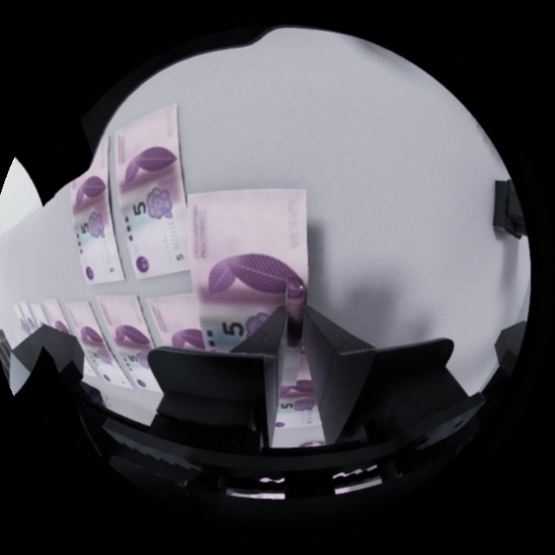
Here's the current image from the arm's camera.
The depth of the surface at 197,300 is 4.4 inches.
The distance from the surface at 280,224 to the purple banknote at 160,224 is 3.8 inches.
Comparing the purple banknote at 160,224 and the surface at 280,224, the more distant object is the purple banknote at 160,224.
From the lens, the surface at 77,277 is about 5.5 inches away.
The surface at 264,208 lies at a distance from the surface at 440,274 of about 7.3 inches.
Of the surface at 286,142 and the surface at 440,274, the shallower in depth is the surface at 286,142.
